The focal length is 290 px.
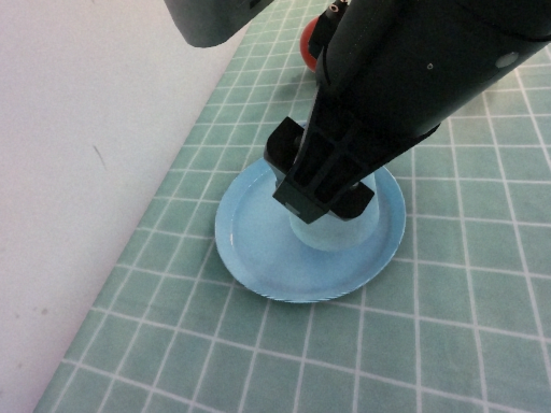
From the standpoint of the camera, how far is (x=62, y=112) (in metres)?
0.254

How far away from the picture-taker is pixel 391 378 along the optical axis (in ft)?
0.657

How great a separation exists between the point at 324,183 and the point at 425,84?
0.047m

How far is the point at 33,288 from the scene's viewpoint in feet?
0.782

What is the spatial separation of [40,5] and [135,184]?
0.568ft

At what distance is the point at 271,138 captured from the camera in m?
0.130

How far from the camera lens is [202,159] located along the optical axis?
0.387m

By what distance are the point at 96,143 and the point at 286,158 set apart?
245 millimetres

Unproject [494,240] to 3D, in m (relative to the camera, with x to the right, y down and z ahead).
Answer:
(0.182, 0.028, 0.239)

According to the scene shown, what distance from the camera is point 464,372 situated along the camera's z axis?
19.2 cm

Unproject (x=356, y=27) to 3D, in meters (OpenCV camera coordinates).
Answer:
(0.027, -0.061, 0.097)

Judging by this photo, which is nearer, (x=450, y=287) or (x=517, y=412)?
(x=517, y=412)

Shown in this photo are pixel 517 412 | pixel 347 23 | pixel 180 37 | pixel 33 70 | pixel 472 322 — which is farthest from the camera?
pixel 180 37

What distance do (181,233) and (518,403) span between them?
12.09 inches

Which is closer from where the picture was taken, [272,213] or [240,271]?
[240,271]

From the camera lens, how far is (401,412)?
188mm

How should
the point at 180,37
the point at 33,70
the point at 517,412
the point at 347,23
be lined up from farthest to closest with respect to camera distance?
1. the point at 180,37
2. the point at 33,70
3. the point at 517,412
4. the point at 347,23

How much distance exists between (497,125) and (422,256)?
18.5 cm

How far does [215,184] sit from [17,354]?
233 mm

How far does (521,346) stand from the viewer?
0.637ft

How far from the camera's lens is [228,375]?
22.4cm

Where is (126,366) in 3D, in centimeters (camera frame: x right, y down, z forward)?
(-12.8, 13.8, 24.8)

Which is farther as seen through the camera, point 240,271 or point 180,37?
point 180,37
